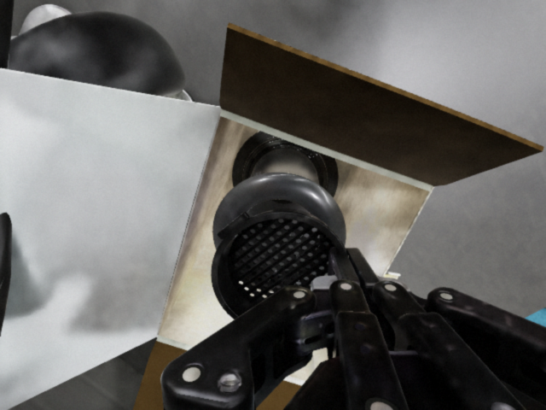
Prompt: Distance from camera: which is greater, pixel (x=157, y=178) or the filter cap at (x=223, y=280)?
Response: the filter cap at (x=223, y=280)

Prompt: Distance from camera: which is greater, pixel (x=507, y=152) or pixel (x=424, y=278)?
Response: pixel (x=424, y=278)

Prompt: Distance from camera: which is greater, pixel (x=304, y=360) or pixel (x=497, y=202)?
Response: pixel (x=497, y=202)

Prompt: Distance from camera: which is greater, pixel (x=244, y=200) or pixel (x=107, y=287)?
Response: pixel (x=244, y=200)

Prompt: Tell me how far it is between pixel (x=507, y=152) and the filter cap at (x=223, y=280). [millimeters]
Response: 135 millimeters

Prompt: How far do you reckon pixel (x=424, y=278) is from pixel (x=497, y=202), in millimeters?
Response: 109 millimeters

